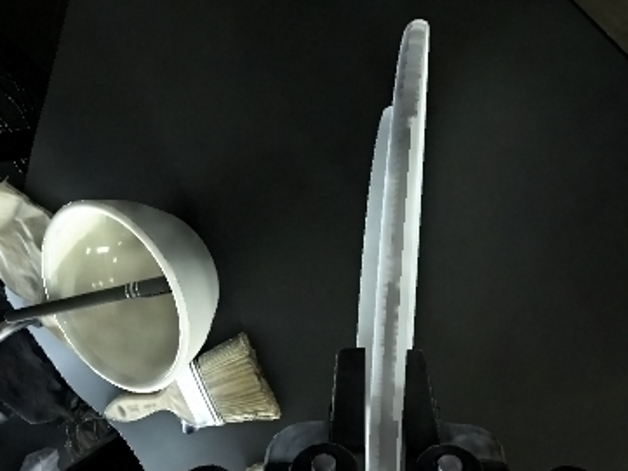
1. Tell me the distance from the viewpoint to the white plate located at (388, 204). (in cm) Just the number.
11.0
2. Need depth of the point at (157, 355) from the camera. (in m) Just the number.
0.388
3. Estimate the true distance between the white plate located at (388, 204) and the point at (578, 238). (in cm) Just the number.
17.9
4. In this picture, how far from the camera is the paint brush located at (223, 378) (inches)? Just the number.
15.4
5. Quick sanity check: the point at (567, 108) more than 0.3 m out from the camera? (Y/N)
N
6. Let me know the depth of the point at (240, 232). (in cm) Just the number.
36.2
